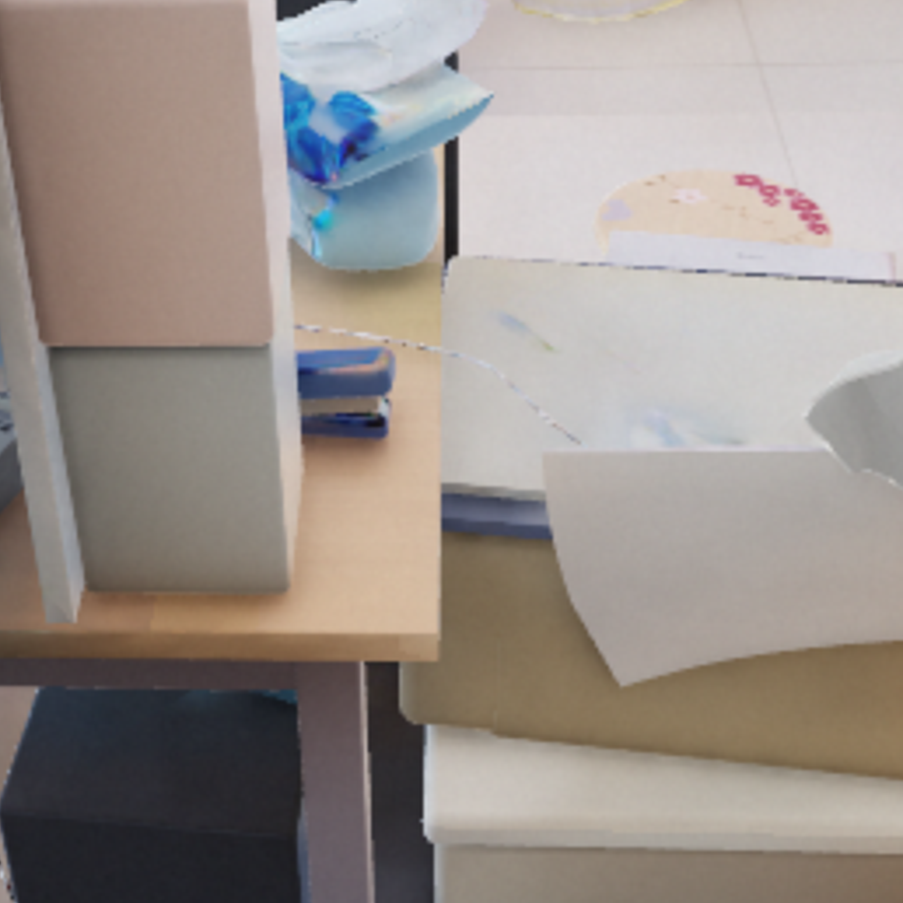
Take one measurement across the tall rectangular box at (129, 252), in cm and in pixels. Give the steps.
True size ≈ 10.9 cm
Edge pixels: (25, 260), (286, 241)
Size in the image = √((286 − 25)² + (260 − 241)²) = 262 px
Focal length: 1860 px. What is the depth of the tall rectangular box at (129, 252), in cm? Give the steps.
Depth = focal length × true size ÷ size in the image = 1860 × 10.9 ÷ 262 = 77.4 cm
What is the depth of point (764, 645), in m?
1.001
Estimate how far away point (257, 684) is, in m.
0.862
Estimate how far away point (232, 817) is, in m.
1.110
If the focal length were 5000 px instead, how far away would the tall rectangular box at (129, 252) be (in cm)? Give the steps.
Depth = focal length × true size ÷ size in the image = 5000 × 10.9 ÷ 262 = 208.0 cm
